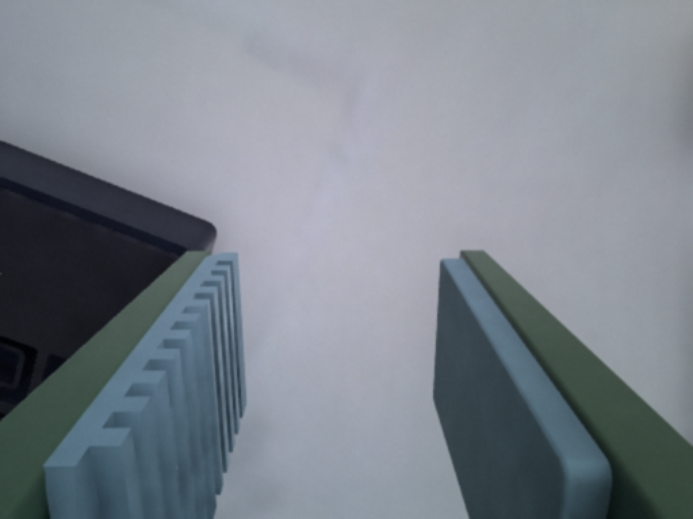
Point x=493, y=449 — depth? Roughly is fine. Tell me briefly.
Point x=493, y=449 is at a depth of 5 cm.
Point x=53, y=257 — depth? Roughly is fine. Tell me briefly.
Point x=53, y=257 is at a depth of 11 cm.
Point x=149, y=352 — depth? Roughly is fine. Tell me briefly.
Point x=149, y=352 is at a depth of 5 cm.
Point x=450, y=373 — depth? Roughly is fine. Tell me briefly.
Point x=450, y=373 is at a depth of 7 cm.
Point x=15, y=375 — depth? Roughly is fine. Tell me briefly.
Point x=15, y=375 is at a depth of 12 cm.
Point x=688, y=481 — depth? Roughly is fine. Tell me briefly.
Point x=688, y=481 is at a depth of 3 cm.
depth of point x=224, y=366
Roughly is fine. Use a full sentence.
The distance from the camera to point x=224, y=366 comes out to 7 cm.
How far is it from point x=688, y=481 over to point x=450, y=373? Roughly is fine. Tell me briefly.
From point x=688, y=481 to point x=450, y=373 it is 4 cm.
